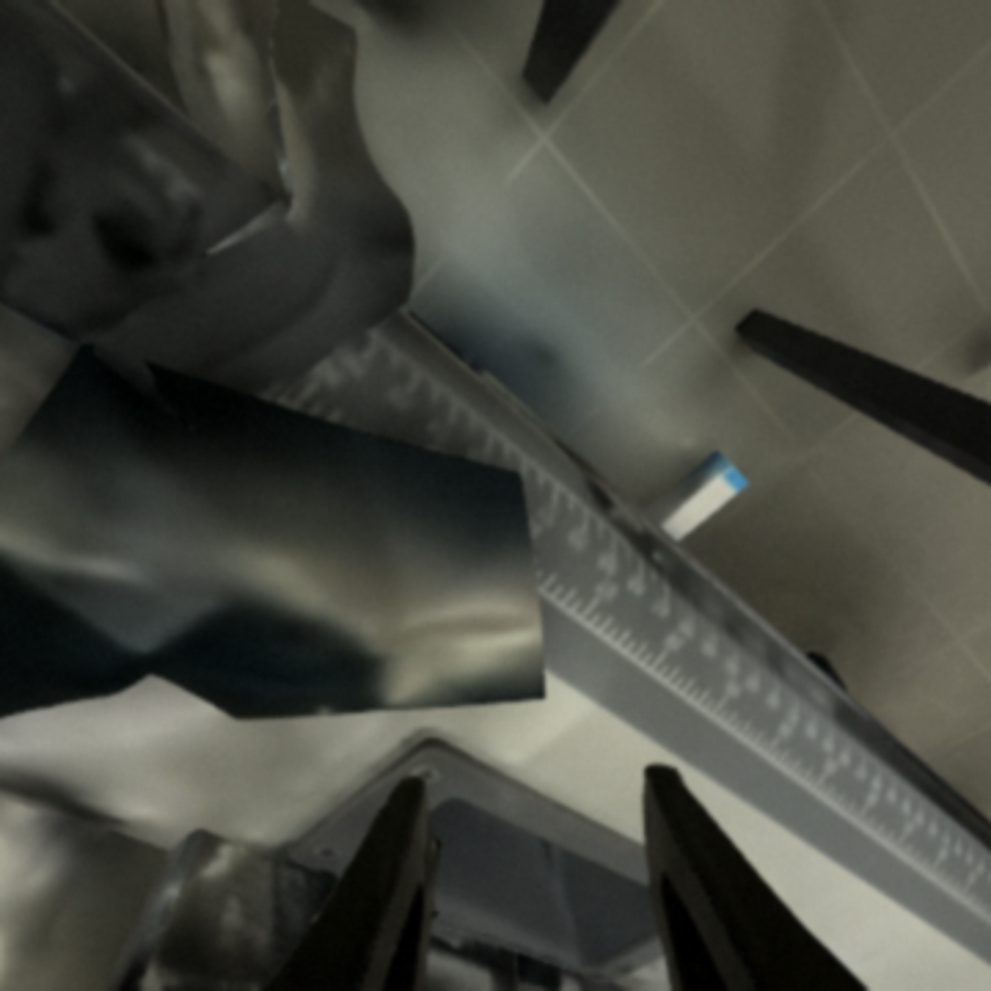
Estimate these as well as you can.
Question: For a student exercise: find the displacement, in the gripper frame, from the fingertips to the black cloth scrap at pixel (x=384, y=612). In meters, please. Answer in a sentence.
Answer: The move that takes the tool tip to the black cloth scrap, in its own frame, is 0.028 metres left, 0.021 metres up and 0.024 metres forward.

Question: Is the tool tip closer to the grey fabric strips at pixel (x=301, y=72) or the spot at (x=136, y=851)? Answer in a sentence.
Answer: Of the two candidates, the grey fabric strips at pixel (x=301, y=72) and the spot at (x=136, y=851), the one nearest the TCP is the spot at (x=136, y=851).

Question: Is the spot at (x=854, y=728) beyond where the jaws end up after a 0.1 metres advance along their pointing direction? Write 1 for yes and 0 for no.
Answer: 0

Question: How should I move — left/right, up/down — so the gripper aims at the spot at (x=72, y=430)? In meters, please. Answer in a sentence.
Answer: The gripper is lined up with the spot at (x=72, y=430) once it moves 0.076 metres left and 0.058 metres up.

